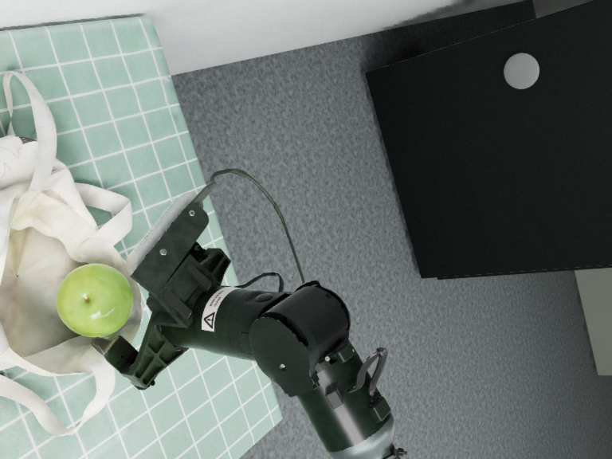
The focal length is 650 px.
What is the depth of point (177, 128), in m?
0.888
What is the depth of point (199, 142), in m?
1.931
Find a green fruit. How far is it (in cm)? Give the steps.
Position in the image: (109, 305)
Opposite edges: (55, 300), (133, 300)
Span in pixels = 133 - 55 = 78 px
Physical span ≈ 7.8 cm
Distance from the camera = focal length × physical span / span in pixels = 650 × 7.8 / 78 = 65.0 cm
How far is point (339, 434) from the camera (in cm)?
47.0
